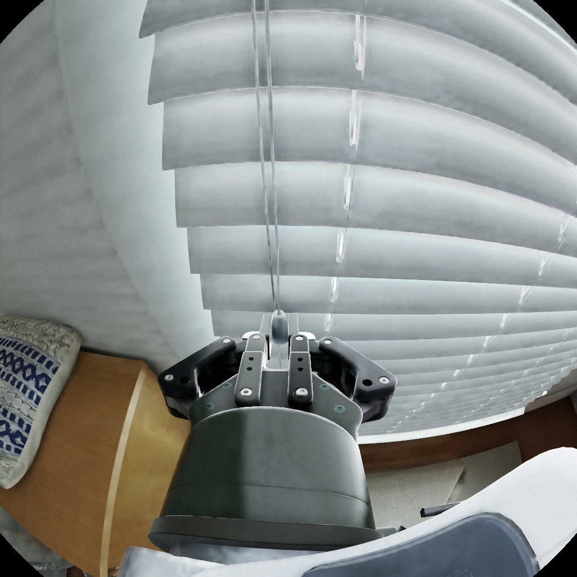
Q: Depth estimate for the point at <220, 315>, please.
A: 0.250 m
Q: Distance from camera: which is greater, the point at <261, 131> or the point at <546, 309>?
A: the point at <546, 309>
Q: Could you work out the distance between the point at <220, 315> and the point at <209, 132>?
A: 0.170 m
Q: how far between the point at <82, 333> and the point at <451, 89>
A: 0.704 m
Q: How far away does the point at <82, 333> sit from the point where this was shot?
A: 0.461 m
